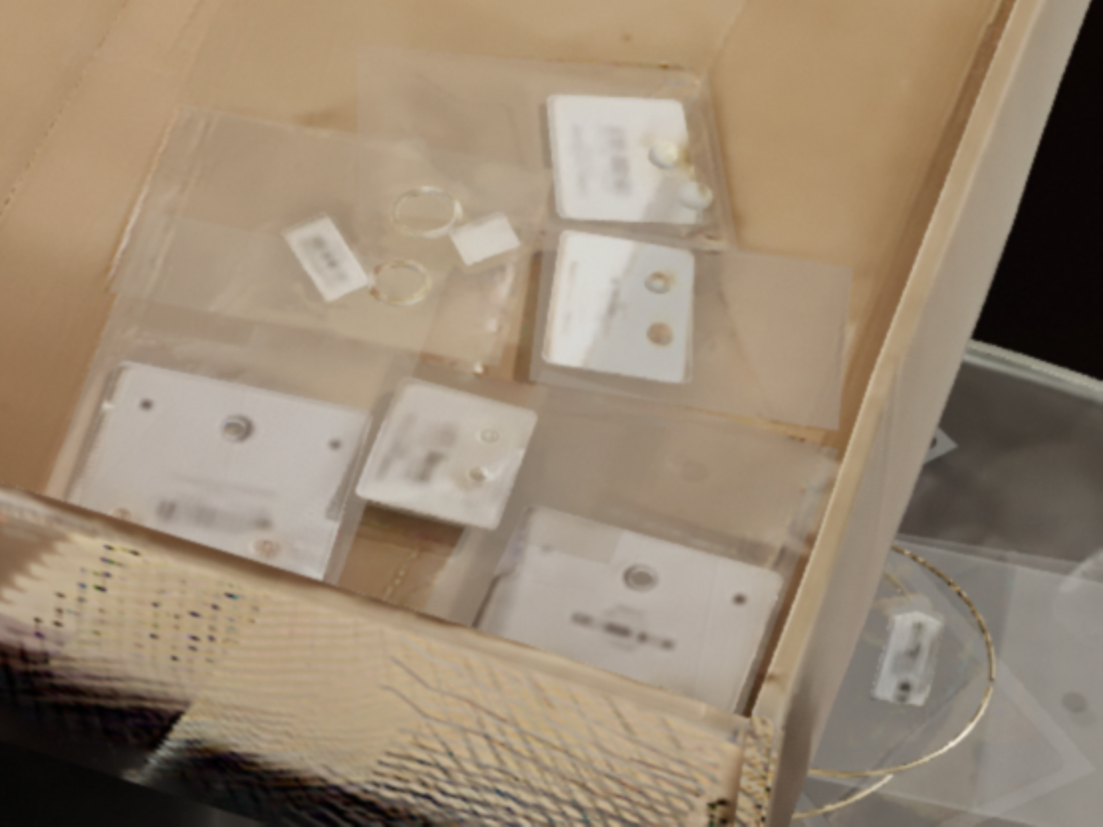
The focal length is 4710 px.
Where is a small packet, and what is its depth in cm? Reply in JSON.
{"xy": [439, 431], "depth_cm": 97.8}
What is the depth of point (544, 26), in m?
1.076
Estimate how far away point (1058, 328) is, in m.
2.094
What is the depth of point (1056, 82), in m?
1.062
